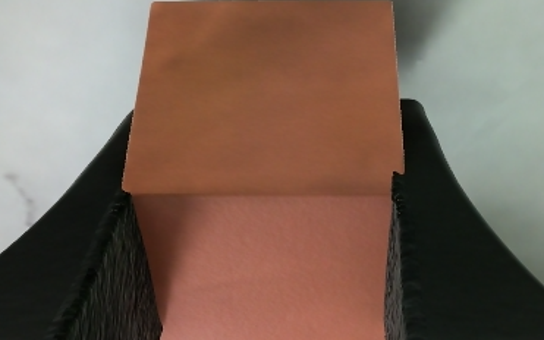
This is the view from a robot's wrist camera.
Is the spot at pixel (241, 120) less than 9 cm out from the lens? Answer yes or no. no
Estimate, in the real 3D scene, the distance from the light red cube @ (266, 170) to the spot at pixel (323, 37). Report lengths in centimeters. Number only. 2.4
Does the spot at pixel (315, 153) appear closer to the camera than the spot at pixel (403, 267) in this picture? Answer yes or no. no
Give me the depth of the light red cube @ (266, 170). Report lengths in centimeters. Number only. 13.0
